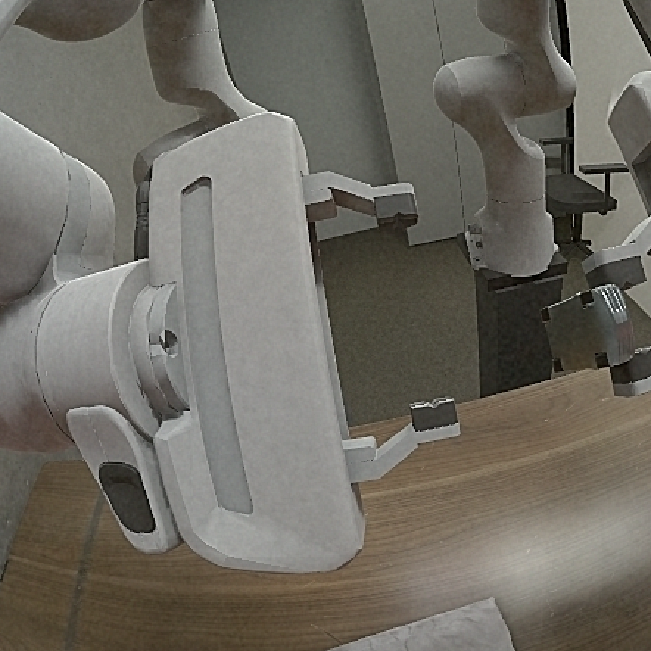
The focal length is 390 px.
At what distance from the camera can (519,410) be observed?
46.4 centimetres

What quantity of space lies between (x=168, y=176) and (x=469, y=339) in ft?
5.958

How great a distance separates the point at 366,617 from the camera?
324mm

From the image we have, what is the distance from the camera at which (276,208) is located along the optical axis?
6.05 inches

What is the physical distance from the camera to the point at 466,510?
0.386 m

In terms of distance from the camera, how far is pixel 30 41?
0.647m

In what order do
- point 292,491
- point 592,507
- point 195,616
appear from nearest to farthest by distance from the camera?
1. point 292,491
2. point 592,507
3. point 195,616

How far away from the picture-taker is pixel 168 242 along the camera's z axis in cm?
16.1

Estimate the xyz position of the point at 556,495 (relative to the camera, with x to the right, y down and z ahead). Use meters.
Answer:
(0.249, 0.195, 0.357)

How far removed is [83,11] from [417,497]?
1.853ft

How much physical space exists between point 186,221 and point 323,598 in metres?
0.389

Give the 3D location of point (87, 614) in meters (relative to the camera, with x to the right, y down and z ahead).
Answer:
(-0.344, 0.391, 0.374)

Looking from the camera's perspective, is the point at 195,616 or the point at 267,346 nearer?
the point at 267,346

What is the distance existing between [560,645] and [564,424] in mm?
274

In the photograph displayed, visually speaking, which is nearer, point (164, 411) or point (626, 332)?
point (626, 332)

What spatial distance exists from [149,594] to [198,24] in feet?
2.419

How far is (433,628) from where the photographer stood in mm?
293

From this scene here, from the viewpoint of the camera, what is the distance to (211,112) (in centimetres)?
51.9

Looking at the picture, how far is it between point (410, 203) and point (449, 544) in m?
0.364

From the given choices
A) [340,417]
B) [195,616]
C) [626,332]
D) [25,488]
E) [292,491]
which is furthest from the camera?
[25,488]

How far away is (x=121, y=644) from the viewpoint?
0.338m

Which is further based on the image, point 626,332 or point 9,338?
point 9,338

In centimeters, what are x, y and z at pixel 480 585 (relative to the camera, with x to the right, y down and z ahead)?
(14.5, 26.4, 31.4)
